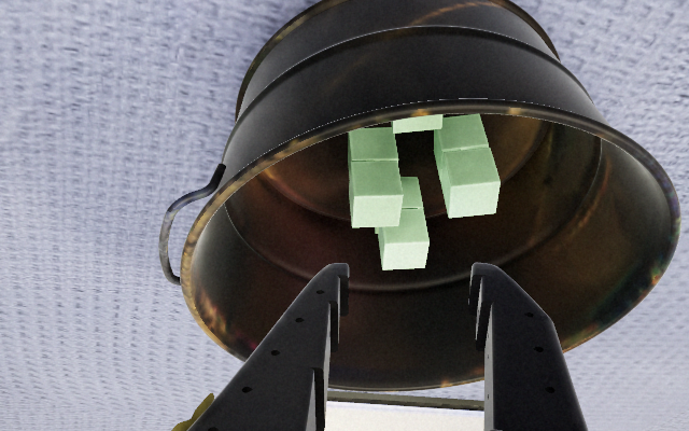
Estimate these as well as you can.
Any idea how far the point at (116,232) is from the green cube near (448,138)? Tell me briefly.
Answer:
Going straight from the point at (116,232) to the green cube near (448,138) covers 7.0 inches.
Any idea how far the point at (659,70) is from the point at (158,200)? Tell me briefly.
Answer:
Going straight from the point at (659,70) to the point at (158,200) covers 9.3 inches.
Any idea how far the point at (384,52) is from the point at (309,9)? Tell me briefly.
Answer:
Going straight from the point at (384,52) to the point at (309,9) covers 2.1 inches.
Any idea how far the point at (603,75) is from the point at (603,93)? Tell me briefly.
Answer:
Going straight from the point at (603,75) to the point at (603,93) covers 0.4 inches.
